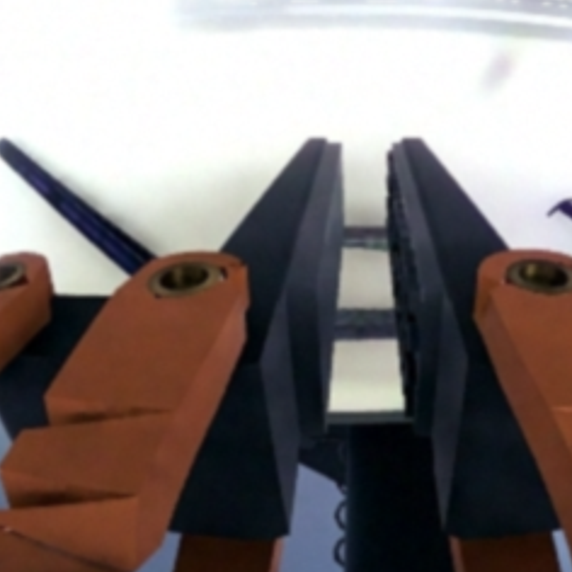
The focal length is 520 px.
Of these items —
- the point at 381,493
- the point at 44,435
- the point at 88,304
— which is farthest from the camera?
the point at 381,493

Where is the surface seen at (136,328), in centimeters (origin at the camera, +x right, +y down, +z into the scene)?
(-1.0, 0.3, 3.4)

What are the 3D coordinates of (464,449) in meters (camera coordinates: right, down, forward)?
(0.014, 0.014, 0.040)

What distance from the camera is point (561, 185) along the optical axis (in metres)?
0.169

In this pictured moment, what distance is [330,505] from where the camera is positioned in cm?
145.6

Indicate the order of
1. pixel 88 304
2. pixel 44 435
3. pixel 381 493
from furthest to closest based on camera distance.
1. pixel 381 493
2. pixel 88 304
3. pixel 44 435

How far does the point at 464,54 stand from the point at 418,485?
37.8 centimetres

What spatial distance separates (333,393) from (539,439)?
8.13 inches

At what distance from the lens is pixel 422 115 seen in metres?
0.165

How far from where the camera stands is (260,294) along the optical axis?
0.154 ft

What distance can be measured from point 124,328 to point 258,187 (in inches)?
6.16

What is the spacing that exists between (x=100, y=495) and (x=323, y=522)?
5.418ft

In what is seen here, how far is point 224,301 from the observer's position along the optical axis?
0.037 m

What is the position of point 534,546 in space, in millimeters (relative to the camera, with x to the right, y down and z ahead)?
(23, 26, 43)

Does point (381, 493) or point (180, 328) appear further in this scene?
point (381, 493)

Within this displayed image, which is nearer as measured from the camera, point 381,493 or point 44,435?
point 44,435

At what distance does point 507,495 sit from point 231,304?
2.9cm

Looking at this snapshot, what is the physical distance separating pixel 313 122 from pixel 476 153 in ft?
0.190

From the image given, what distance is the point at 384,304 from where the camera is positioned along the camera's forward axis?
202 millimetres

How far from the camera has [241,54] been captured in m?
0.164

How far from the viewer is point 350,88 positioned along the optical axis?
16.4 centimetres

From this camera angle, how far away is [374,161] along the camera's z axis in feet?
0.575
